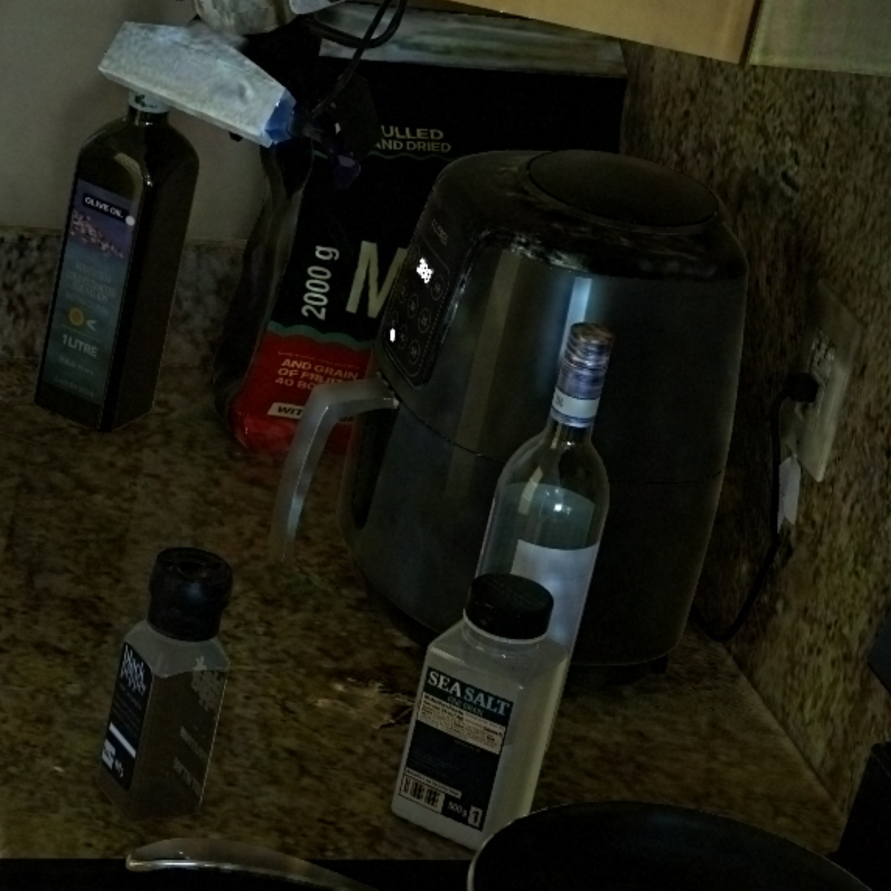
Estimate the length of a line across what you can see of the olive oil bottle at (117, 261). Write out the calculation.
True span ≈ 9.3 cm
Endpoints: (59, 250), (178, 273)
Span in the image = √((178 - 59)² + (273 - 250)²) = 121 px
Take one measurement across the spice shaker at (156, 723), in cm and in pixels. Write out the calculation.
True span ≈ 6.9 cm
Endpoints: (109, 714), (214, 735)
Span in the image = √((214 - 109)² + (735 - 714)²) = 107 px
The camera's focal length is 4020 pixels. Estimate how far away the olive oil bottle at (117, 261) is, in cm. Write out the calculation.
Depth = focal length · true span / span in the image = 4020 · 9.3 / 121 = 309.0 cm
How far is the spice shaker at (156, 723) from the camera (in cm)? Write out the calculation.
Depth = focal length · true span / span in the image = 4020 · 6.9 / 107 = 259.2 cm
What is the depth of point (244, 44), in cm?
263.8
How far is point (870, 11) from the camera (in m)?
2.296
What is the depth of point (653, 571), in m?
2.787
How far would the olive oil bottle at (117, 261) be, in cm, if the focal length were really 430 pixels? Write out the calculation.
Depth = focal length · true span / span in the image = 430 · 9.3 / 121 = 33.0 cm
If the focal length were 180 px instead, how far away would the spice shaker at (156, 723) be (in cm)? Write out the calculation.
Depth = focal length · true span / span in the image = 180 · 6.9 / 107 = 11.6 cm
